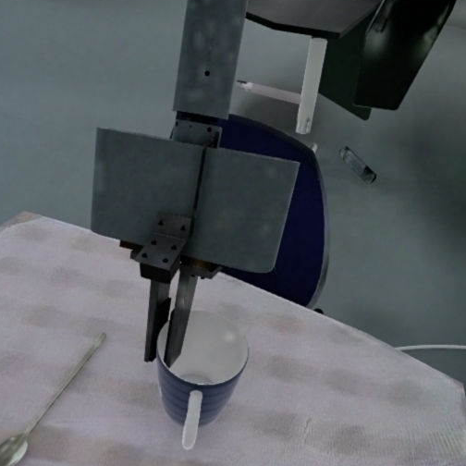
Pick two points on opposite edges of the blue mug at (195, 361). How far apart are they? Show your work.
Real size ≈ 10.6 cm
Endpoints: (168, 417), (220, 314)
Size in pixels = √((220 − 168)² + (417 − 314)²) = 115 px
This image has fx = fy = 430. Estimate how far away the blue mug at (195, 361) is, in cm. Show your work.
Depth = focal length × real size / size in pixels = 430 × 10.6 / 115 = 39.6 cm
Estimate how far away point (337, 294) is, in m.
1.74
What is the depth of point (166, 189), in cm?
32.1
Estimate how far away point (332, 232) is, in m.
2.06
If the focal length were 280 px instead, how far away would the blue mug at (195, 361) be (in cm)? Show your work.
Depth = focal length × real size / size in pixels = 280 × 10.6 / 115 = 25.8 cm
